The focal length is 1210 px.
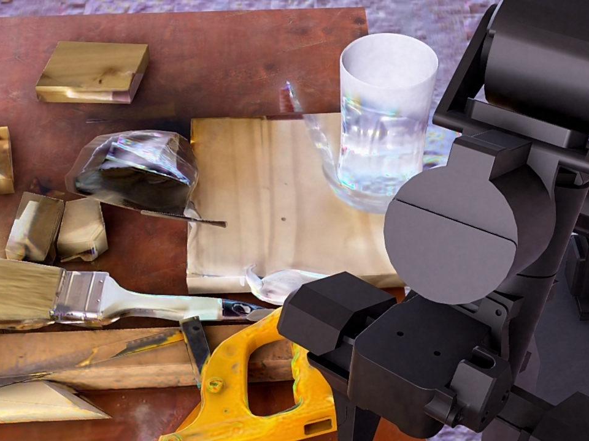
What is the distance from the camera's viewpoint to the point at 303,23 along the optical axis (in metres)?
1.260

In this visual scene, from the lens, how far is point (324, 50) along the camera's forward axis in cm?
122.2

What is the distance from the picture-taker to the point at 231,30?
1.252 m

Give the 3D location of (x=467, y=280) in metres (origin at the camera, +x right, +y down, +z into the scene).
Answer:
(0.070, 0.024, 0.488)

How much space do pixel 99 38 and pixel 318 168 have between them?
32.6 cm

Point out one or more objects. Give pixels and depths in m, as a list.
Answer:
- brown wood strip [4, 358]: 0.884 m
- small wooden block [89, 234]: 0.982 m
- translucent drinking glass [392, 122]: 0.952 m
- yellowish wooden block [106, 73]: 1.165 m
- white handled paintbrush [43, 286]: 0.923 m

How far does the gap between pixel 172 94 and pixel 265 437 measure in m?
0.465

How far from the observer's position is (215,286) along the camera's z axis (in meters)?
0.954

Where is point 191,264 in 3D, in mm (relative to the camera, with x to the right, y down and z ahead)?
(-81, 35, 959)

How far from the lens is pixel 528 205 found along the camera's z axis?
1.626 ft

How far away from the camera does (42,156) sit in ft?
3.611

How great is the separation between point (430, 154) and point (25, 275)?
159.8 cm

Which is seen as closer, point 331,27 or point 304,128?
point 304,128

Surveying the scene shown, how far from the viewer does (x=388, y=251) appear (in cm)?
50.2

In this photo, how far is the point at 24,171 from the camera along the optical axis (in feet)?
3.558

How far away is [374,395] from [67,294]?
432 millimetres

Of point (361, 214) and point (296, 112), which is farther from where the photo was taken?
point (296, 112)

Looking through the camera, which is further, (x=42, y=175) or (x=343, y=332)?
(x=42, y=175)
